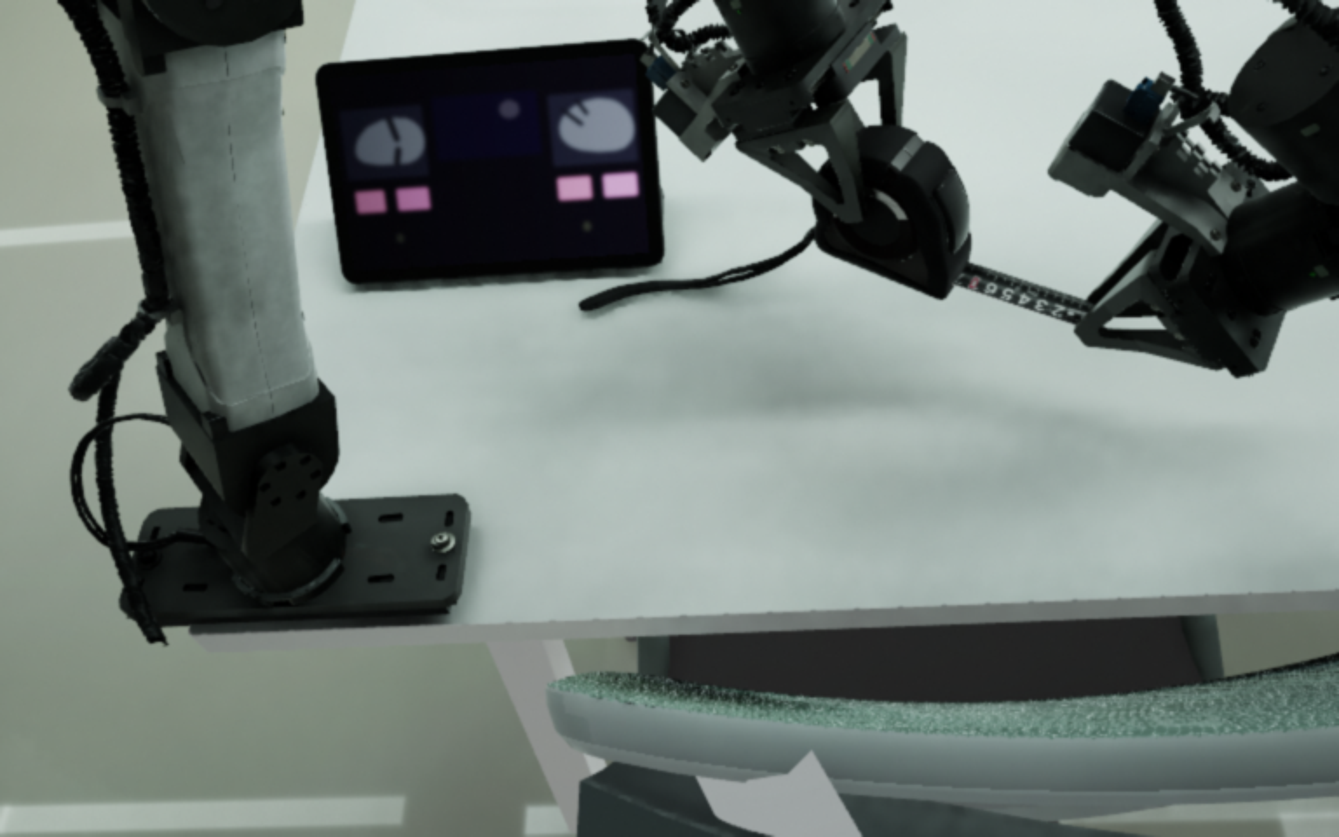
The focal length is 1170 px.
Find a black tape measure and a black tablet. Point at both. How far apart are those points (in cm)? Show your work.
Black tape measure: pixel (900, 201), depth ≈ 64.6 cm
Black tablet: pixel (541, 192), depth ≈ 79.6 cm
Gap across the image ≈ 21.7 cm
Depth gap = 79.6 − 64.6 = 15.0 cm
Straight-line distance = √(gap across the image² + depth gap²) = √(21.7² + 15.0²) = 26.4 cm
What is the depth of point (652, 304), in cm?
79.1
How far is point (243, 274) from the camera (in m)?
0.511
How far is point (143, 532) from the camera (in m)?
0.701
